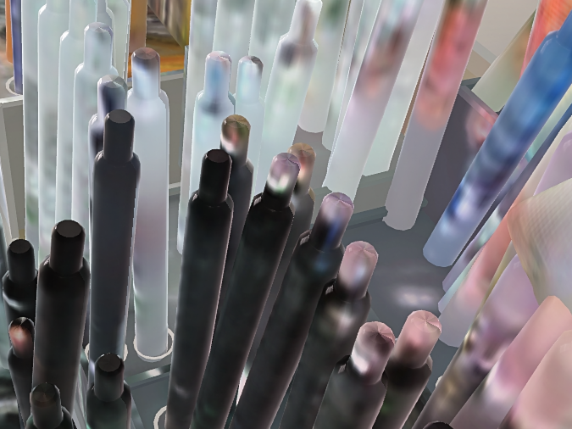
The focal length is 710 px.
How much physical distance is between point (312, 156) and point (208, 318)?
0.164 feet

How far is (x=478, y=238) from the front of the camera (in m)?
0.187

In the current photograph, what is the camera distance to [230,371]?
17.0cm

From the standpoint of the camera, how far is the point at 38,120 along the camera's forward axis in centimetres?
20.2

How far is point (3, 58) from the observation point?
257mm

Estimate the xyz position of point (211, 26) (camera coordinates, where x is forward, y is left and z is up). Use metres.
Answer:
(0.204, 0.021, 0.054)

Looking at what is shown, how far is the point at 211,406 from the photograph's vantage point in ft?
0.590

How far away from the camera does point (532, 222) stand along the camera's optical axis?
11.7 cm

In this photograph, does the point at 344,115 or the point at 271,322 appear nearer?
the point at 271,322

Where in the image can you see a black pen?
(204, 288)

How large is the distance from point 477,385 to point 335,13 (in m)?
0.113

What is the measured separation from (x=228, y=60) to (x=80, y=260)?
55mm

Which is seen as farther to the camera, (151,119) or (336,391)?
(151,119)

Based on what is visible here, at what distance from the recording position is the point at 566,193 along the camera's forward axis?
0.365 ft

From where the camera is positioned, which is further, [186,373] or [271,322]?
[186,373]

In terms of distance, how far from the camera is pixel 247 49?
199mm

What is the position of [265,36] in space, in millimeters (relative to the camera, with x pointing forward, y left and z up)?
(181, 5, 45)

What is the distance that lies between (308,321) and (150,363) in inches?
3.87
